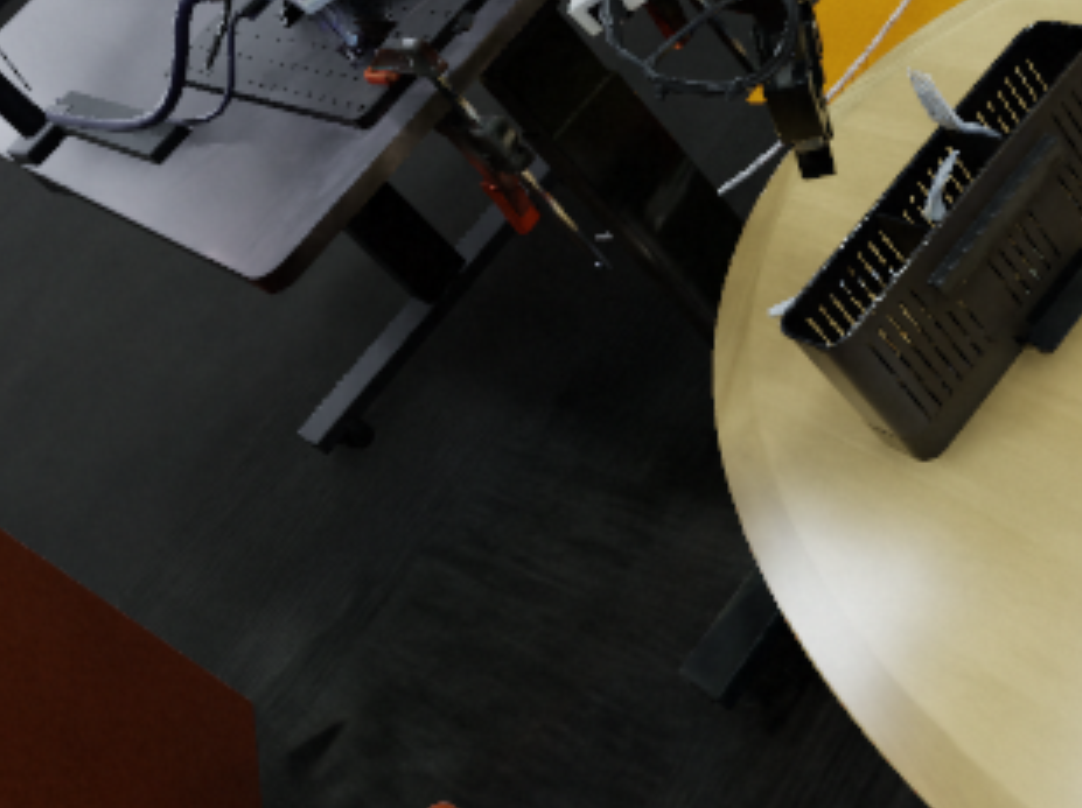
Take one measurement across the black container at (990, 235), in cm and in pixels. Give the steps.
Real size ≈ 10.8 cm
Edges: (905, 164), (1043, 279)
Size in the image = √((1043 - 905)² + (279 - 164)²) = 180 px
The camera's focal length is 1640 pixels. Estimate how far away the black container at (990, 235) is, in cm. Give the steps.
Distance from the camera = focal length × real size / size in the image = 1640 × 10.8 / 180 = 98.4 cm
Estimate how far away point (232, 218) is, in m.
1.289
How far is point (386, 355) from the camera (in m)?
2.427
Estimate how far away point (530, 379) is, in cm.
229.5
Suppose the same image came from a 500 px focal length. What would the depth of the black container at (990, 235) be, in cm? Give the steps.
Distance from the camera = focal length × real size / size in the image = 500 × 10.8 / 180 = 30.0 cm
